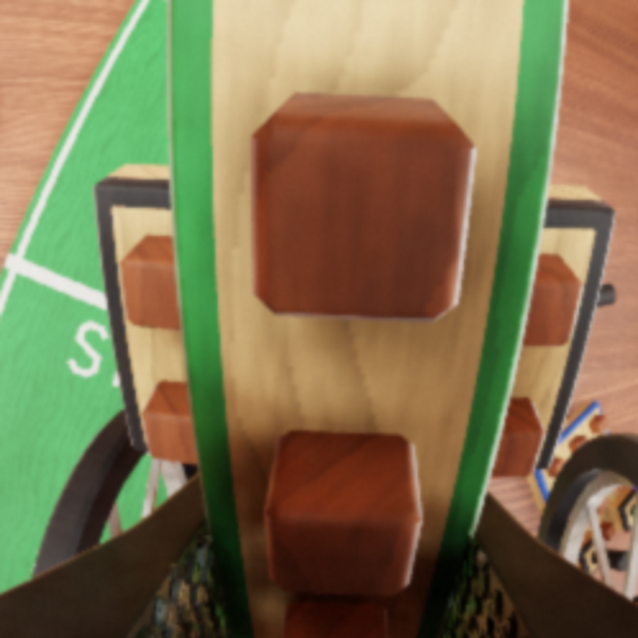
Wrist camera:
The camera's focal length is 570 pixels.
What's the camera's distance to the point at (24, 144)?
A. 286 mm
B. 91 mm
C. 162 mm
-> A. 286 mm
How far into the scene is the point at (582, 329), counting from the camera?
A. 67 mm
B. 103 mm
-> B. 103 mm
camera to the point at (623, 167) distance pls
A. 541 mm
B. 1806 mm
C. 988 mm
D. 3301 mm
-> A. 541 mm
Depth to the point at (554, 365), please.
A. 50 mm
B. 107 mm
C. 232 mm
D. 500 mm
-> B. 107 mm
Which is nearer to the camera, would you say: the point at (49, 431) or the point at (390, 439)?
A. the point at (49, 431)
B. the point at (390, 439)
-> B. the point at (390, 439)
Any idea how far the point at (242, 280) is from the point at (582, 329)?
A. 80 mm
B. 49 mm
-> A. 80 mm
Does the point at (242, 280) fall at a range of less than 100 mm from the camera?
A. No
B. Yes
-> B. Yes
